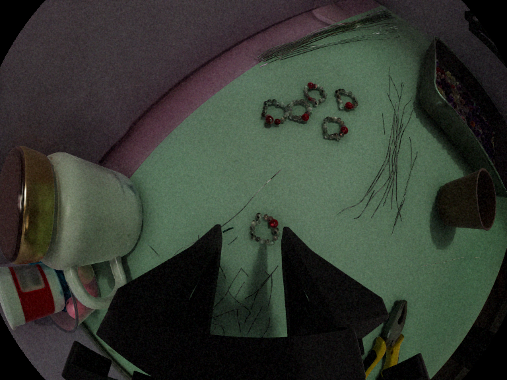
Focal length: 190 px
Q1. Along the viewing direction, how far away is the brown cup? Measure in centimeters. Leave out the unit.
A1. 11.2

Q2. What left/right and up/down correction puts point (217, 111) dead ahead of the jaws? Measure in centimeters. Leave out the unit. Count right and up as positive.
A2. -3.7, 6.0

Q3. How far should the end effector advance along its axis to be level with point (146, 84)? Measure in centimeters. Leave out the unit.
A3. 9.4

Q4. Is the gripper currently to the right of the beaded ring near (270, 220), so that it must move left?
A4. No.

Q5. Along the approach direction, how far is the beaded ring near (270, 220) past the fingertips? Measure in centimeters. Leave out the unit.
A5. 3.6

Q6. Teleop check — nudging the hand 3 cm forward, would it still be short of point (134, 55)?
A6. Yes.

